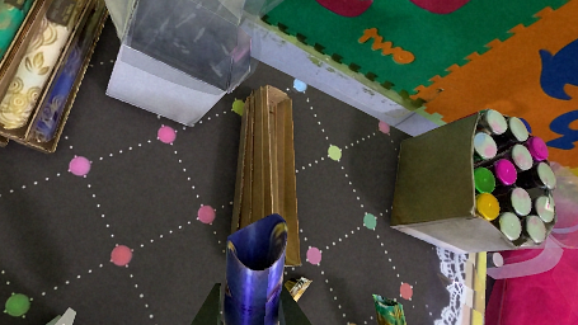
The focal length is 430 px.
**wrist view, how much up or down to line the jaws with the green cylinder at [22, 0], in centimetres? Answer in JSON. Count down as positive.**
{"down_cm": -8.6}

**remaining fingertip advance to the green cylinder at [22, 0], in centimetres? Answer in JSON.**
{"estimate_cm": 18.6}

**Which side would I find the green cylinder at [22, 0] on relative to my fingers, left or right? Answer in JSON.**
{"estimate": "left"}

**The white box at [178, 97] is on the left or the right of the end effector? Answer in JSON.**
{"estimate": "left"}

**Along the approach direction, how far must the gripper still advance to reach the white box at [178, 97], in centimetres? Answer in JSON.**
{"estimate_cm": 18.2}

